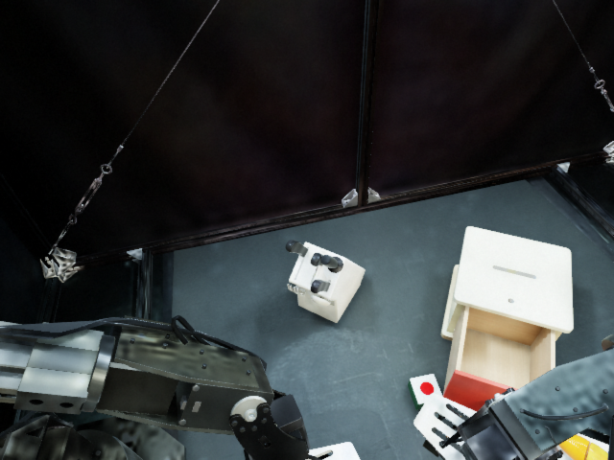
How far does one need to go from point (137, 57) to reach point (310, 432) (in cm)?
56.5

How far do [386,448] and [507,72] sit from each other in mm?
640

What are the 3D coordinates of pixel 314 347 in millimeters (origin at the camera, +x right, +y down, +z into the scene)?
(11, 185, 659)

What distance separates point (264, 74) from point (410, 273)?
0.417 m

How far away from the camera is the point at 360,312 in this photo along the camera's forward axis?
0.698m

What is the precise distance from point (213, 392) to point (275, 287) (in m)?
0.468

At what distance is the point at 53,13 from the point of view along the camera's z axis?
0.511 m

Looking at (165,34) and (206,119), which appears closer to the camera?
(165,34)

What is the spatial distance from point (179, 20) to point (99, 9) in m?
0.096

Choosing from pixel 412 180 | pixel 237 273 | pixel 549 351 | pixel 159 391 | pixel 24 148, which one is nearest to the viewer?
pixel 159 391

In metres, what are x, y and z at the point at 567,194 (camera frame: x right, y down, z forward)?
(0.542, -0.075, 0.870)

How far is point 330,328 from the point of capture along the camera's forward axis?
68.1 cm

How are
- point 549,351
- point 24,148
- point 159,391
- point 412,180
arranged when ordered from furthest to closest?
point 412,180 → point 24,148 → point 549,351 → point 159,391

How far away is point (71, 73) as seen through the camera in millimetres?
564

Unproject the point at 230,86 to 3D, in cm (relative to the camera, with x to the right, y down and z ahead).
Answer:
(-11.5, -21.6, 63.0)

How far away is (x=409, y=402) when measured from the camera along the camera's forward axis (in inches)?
23.40

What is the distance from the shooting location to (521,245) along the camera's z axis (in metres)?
0.639

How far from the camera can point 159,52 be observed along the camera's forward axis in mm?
571

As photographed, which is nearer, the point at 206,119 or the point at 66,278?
the point at 206,119

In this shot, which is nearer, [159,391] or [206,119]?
[159,391]

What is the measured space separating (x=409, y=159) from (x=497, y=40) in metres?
0.245

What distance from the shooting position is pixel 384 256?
30.63 inches

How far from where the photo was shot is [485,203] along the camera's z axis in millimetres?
860
